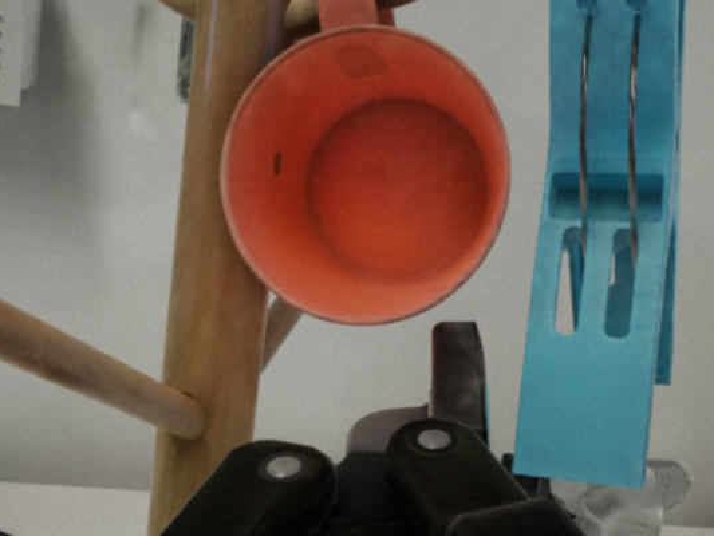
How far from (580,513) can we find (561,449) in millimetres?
396

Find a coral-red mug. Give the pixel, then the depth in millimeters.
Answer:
(369, 133), 233 millimeters

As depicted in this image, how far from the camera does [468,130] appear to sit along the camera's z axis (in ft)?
0.74

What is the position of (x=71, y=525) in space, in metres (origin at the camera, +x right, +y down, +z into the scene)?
(-0.182, 0.164, 0.637)

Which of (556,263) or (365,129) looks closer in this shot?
(556,263)

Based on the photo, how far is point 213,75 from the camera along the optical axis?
21.3 cm

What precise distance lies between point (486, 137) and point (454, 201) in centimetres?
2.2

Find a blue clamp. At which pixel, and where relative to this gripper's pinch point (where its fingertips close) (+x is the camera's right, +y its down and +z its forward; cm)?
[631,194], offset (0.3, -2.9, 0.0)

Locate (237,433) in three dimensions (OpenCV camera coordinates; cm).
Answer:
(-2.7, 3.8, 23.0)

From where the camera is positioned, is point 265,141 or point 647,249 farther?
point 265,141

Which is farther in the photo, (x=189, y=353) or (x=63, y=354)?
(x=189, y=353)

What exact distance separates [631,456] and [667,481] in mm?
435

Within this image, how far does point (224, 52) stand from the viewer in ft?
0.69

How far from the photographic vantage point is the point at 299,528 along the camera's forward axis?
112 millimetres

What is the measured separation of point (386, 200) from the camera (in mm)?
232

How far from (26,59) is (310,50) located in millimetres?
480

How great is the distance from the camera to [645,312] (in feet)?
0.56

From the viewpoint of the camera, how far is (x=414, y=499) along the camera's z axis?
0.372 feet

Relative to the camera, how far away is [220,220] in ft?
0.71
